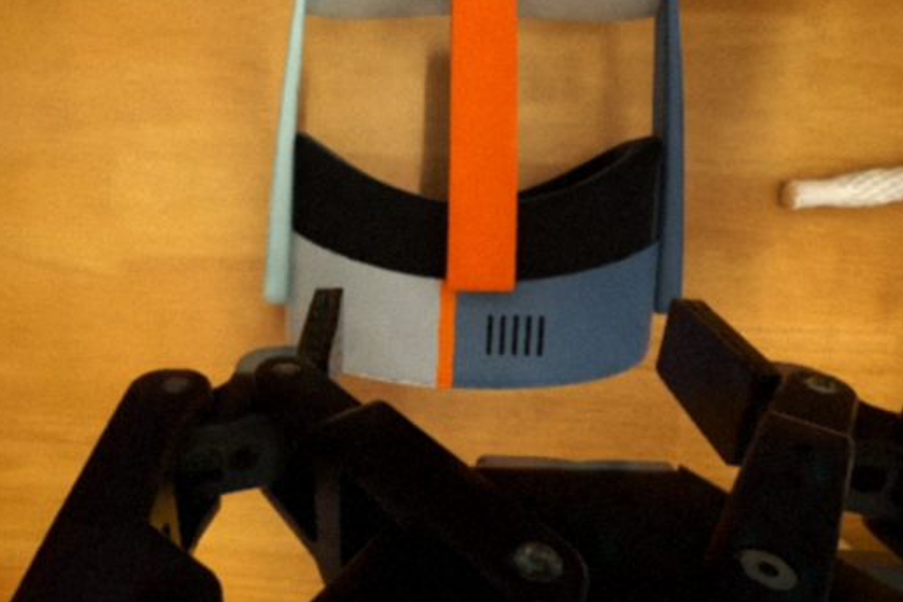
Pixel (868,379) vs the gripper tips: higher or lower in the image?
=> In the image, pixel (868,379) appears lower than the gripper tips.
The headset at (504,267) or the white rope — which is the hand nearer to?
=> The nearer one: the headset.
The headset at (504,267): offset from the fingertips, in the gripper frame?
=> It's 15 mm right, 14 mm down and 66 mm forward.
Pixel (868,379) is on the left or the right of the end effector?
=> Hmm, right.
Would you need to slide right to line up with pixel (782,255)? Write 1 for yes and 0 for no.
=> 1
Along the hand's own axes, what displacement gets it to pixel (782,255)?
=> In the gripper's frame, the offset from the fingertips to pixel (782,255) is 176 mm right, 43 mm down and 159 mm forward.
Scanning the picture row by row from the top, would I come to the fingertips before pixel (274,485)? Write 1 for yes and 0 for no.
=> 1.
